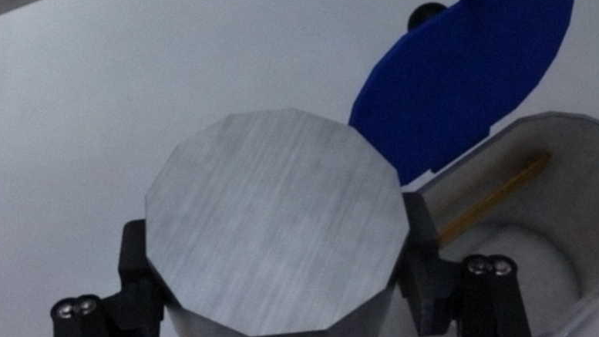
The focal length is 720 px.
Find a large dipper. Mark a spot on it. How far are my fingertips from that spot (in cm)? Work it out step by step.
Where the fingertips would meet: pixel (274, 240), depth ≈ 18.1 cm
Large dipper: pixel (227, 251), depth ≈ 15.6 cm
Ahead = object depth - fingertip depth = 15.6 - 18.1 = -2.5 cm
Right of the fingertips ≈ -1.2 cm
Down from the fingertips ≈ 0.1 cm
Distance = sqrt(ahead^2 + right^2 + down^2) = sqrt((-2.5)^2 + (-1.2)^2 + 0.1^2) = 2.8 cm
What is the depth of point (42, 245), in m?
0.480
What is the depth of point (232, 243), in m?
0.157
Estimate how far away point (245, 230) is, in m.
0.159
